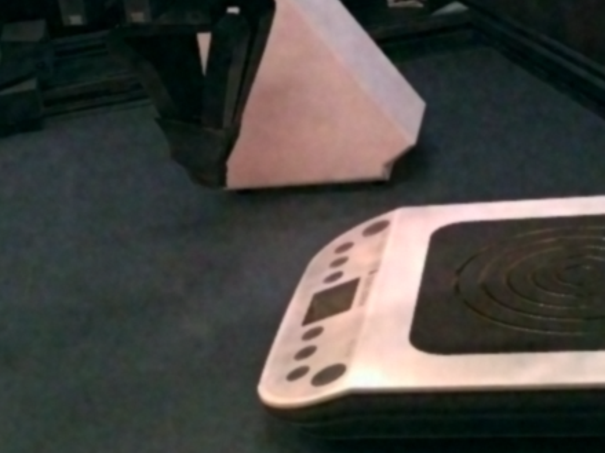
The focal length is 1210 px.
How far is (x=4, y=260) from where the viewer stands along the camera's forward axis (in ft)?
2.046

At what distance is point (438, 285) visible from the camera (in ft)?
1.469

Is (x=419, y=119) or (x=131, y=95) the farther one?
(x=131, y=95)

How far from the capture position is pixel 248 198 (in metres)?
0.660

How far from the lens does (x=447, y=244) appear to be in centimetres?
48.2

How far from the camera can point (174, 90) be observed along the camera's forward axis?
1.608ft

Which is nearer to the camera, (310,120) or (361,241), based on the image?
(361,241)

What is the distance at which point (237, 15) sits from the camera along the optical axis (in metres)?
0.472

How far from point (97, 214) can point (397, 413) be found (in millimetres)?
323

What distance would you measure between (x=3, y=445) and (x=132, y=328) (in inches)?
3.73

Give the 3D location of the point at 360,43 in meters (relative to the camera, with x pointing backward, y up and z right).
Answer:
(-0.663, 0.101, 0.032)

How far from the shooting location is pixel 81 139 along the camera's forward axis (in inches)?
31.96

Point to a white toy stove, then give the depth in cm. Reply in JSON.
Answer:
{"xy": [363, 362], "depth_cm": 40.1}

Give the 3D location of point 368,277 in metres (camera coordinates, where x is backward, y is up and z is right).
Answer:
(-0.468, -0.020, 0.025)

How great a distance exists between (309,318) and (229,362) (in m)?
0.048

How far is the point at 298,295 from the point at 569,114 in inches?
11.74

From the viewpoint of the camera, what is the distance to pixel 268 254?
1.919 ft
